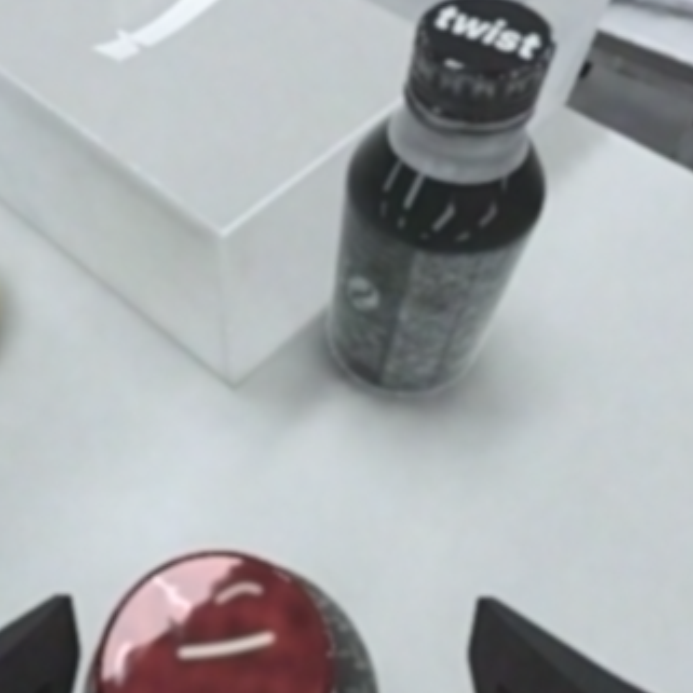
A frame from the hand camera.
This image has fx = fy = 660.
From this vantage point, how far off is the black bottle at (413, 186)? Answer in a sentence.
In camera coordinates, the black bottle at (413, 186) has a depth of 20.9 centimeters.
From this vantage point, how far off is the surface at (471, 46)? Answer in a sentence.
In camera coordinates, the surface at (471, 46) has a depth of 19.0 centimeters.
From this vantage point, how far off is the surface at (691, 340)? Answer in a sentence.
In camera coordinates, the surface at (691, 340) has a depth of 31.6 centimeters.
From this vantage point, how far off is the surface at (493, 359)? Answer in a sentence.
In camera coordinates, the surface at (493, 359) has a depth of 29.9 centimeters.
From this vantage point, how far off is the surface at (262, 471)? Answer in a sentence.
In camera coordinates, the surface at (262, 471) has a depth of 25.5 centimeters.
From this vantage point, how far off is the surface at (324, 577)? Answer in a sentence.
In camera coordinates, the surface at (324, 577) has a depth of 23.1 centimeters.
